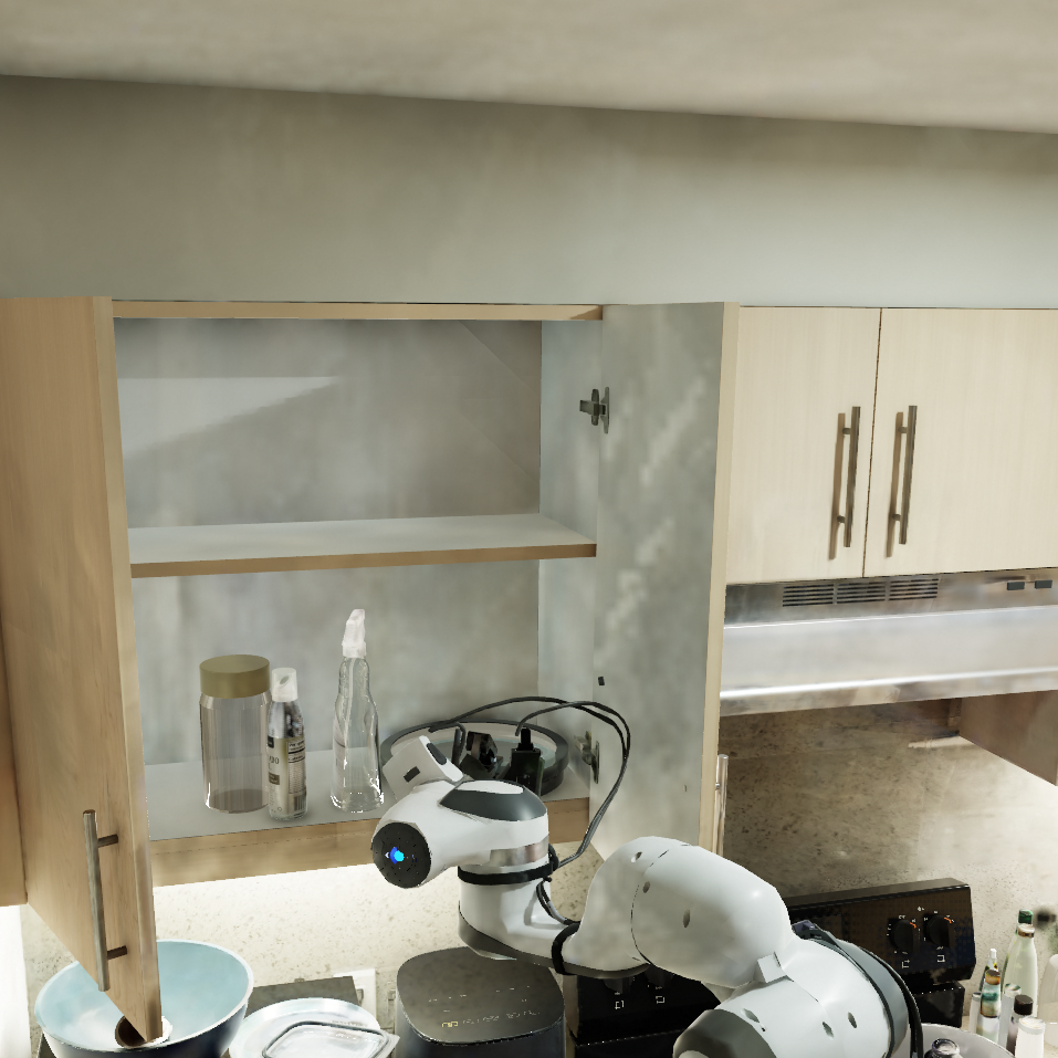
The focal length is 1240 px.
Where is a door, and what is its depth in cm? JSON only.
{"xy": [1039, 379], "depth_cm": 186.0}
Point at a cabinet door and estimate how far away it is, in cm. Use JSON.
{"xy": [65, 848], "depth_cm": 145.6}
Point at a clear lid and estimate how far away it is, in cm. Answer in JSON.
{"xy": [318, 1057], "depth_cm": 179.6}
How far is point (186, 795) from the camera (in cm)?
182.6
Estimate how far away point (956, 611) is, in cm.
190.6
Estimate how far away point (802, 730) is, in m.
2.22
